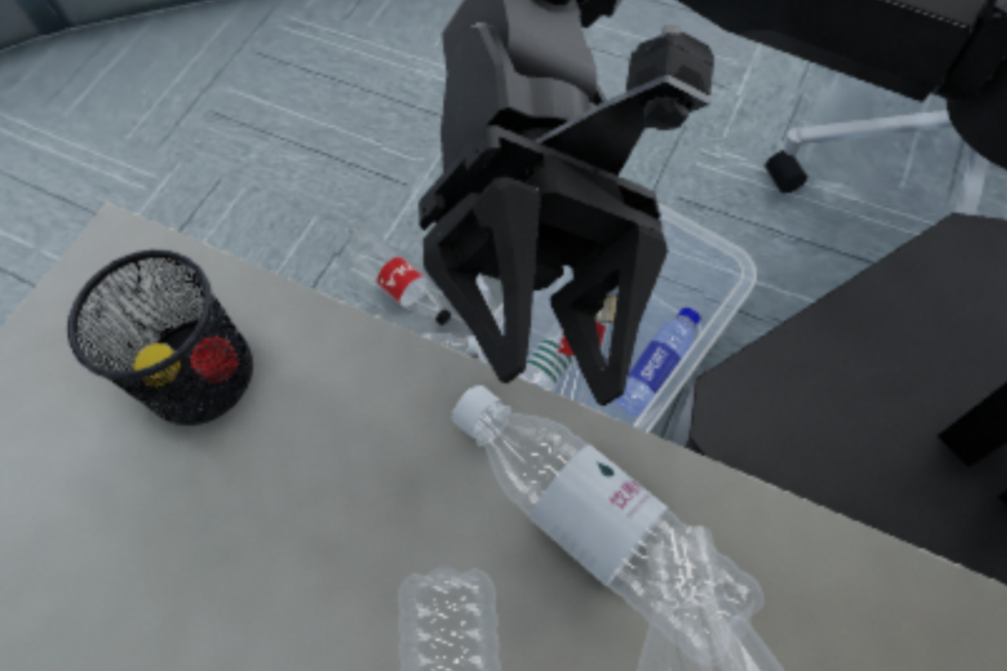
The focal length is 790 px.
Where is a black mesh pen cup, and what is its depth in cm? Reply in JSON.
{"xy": [181, 339], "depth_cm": 59.7}
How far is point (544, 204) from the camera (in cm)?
34.4
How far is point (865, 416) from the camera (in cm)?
103.8
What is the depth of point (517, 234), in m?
0.322
